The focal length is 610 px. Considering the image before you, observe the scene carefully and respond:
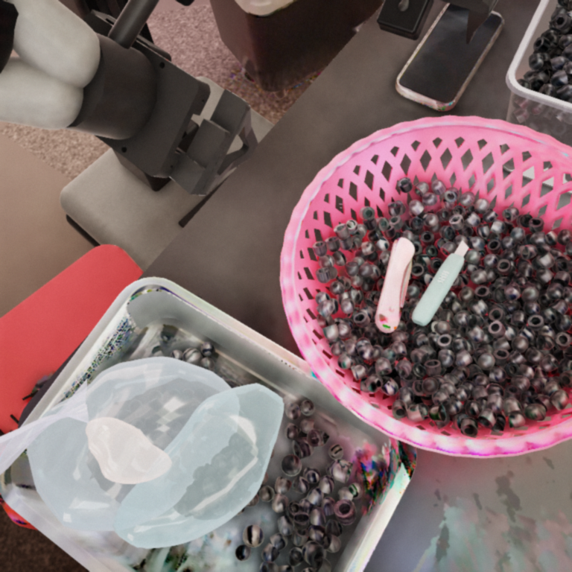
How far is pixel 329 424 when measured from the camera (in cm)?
56.6

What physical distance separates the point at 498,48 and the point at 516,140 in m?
0.226

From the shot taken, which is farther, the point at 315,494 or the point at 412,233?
the point at 412,233

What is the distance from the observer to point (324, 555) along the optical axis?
513mm

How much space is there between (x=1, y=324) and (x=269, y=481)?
578mm

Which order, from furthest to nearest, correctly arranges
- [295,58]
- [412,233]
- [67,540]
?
[295,58] → [412,233] → [67,540]

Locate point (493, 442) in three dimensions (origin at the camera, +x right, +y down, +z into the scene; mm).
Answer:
(154, 116, 454)

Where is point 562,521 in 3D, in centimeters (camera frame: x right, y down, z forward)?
(23.4, 20.0, 51.9)

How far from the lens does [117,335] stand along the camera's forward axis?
1.939 ft

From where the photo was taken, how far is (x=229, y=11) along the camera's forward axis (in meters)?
1.466

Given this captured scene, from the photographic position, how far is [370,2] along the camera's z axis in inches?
59.47

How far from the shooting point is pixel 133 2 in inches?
13.78

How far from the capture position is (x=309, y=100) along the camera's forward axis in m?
0.725

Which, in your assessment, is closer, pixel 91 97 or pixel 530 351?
pixel 91 97

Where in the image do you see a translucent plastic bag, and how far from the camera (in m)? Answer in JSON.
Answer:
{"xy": [156, 443], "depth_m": 0.501}

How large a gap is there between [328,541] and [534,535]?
0.174 metres

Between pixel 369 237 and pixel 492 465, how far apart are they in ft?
0.782

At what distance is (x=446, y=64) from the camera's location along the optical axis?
714 millimetres
